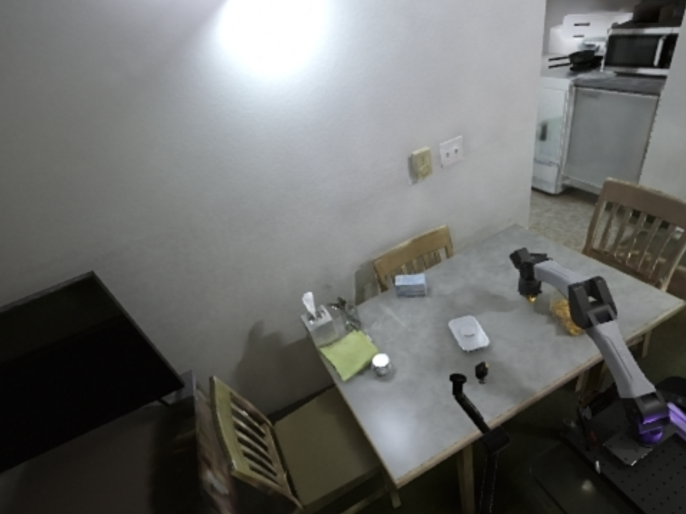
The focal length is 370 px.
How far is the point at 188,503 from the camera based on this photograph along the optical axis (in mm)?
1196

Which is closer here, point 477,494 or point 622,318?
point 622,318

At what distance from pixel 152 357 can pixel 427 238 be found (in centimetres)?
132.6

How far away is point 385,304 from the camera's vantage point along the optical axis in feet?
5.540

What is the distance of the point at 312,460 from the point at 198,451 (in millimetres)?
460

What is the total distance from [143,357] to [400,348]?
1009mm

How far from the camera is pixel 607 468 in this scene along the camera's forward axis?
0.990m

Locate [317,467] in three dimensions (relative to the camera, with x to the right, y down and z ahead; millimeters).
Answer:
(-110, 862, 1454)

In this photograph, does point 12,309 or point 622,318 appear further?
point 622,318

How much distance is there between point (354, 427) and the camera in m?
1.560

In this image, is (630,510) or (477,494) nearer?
(630,510)

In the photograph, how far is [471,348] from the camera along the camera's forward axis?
135.6 centimetres

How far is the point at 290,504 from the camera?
4.223ft

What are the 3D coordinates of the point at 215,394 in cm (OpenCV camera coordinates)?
(-47.7, 51.2, 131.6)

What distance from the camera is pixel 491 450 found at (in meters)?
0.814

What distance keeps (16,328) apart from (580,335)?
1.928 meters

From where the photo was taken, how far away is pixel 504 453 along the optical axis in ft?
5.799
